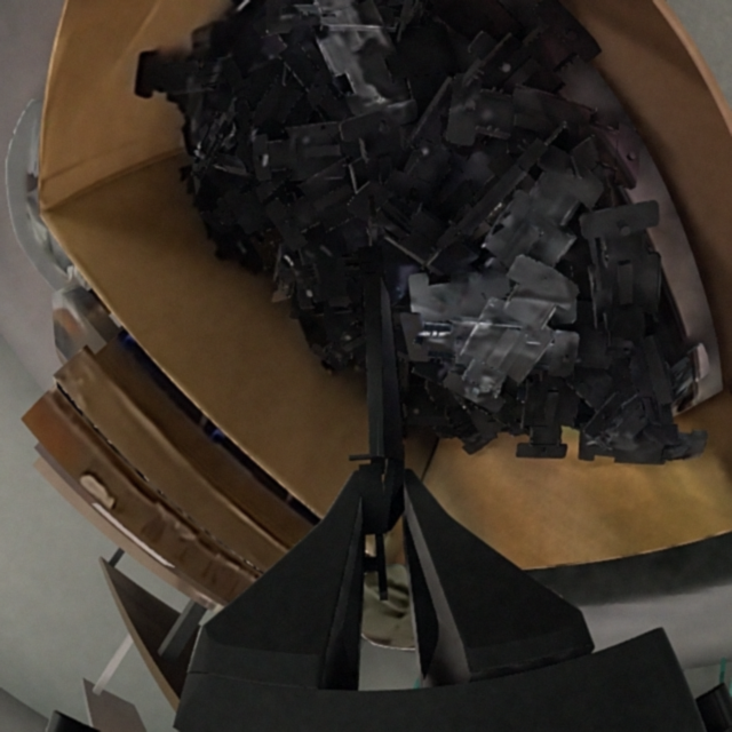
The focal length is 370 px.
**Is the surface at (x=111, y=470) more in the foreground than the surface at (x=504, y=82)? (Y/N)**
N.

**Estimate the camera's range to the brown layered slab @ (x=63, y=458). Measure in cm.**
26.7

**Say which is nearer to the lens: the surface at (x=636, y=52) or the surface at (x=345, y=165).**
surface at (x=636, y=52)

